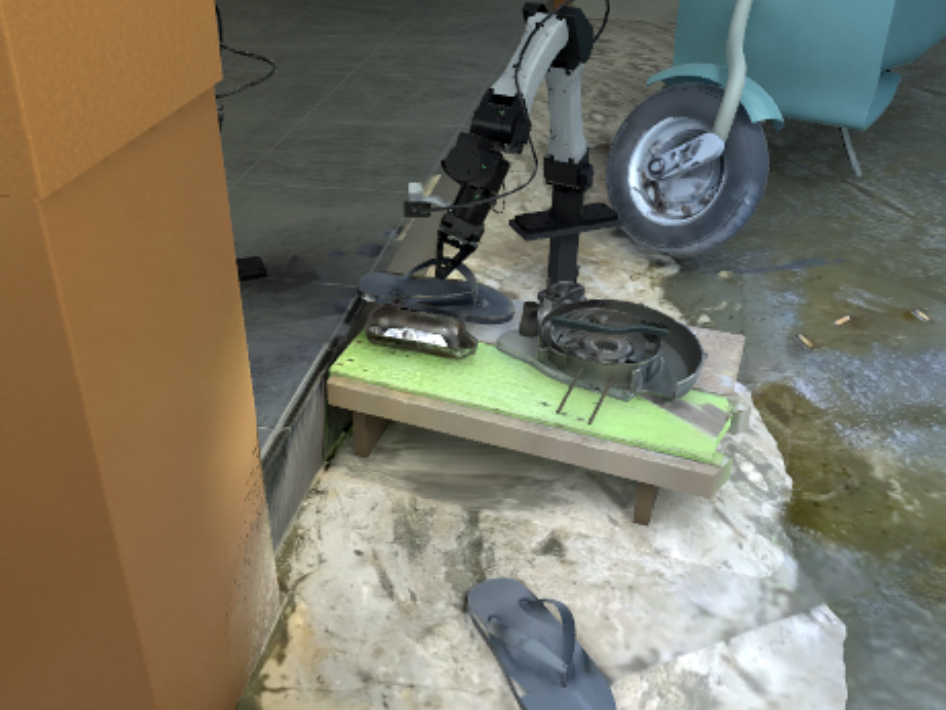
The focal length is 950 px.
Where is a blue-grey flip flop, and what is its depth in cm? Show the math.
Pixel: (520, 649)
Opposite edges: (502, 671), (576, 630)
Size in pixels = √((576 - 502)² + (671 - 630)²) = 85 px
True size ≈ 9.9 cm
Depth = focal length × true size / size in pixels = 950 × 9.9 / 85 = 110.6 cm
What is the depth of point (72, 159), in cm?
64.8
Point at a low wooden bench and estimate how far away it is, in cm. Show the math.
Pixel: (384, 376)
Opposite edges: (330, 374), (724, 434)
Size in pixels = √((724 - 330)² + (434 - 374)²) = 399 px
True size ≈ 56.8 cm
Depth = focal length × true size / size in pixels = 950 × 56.8 / 399 = 135.2 cm
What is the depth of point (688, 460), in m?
1.26
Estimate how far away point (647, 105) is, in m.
2.00
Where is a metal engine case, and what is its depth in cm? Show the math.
Pixel: (380, 317)
Opposite edges: (365, 322), (477, 343)
Size in pixels = √((477 - 365)² + (343 - 322)²) = 114 px
True size ≈ 18.3 cm
Depth = focal length × true size / size in pixels = 950 × 18.3 / 114 = 152.5 cm
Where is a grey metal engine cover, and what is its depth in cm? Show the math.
Pixel: (594, 362)
Opposite edges: (523, 314), (676, 399)
Size in pixels = √((676 - 523)² + (399 - 314)²) = 175 px
True size ≈ 26.7 cm
Depth = focal length × true size / size in pixels = 950 × 26.7 / 175 = 144.9 cm
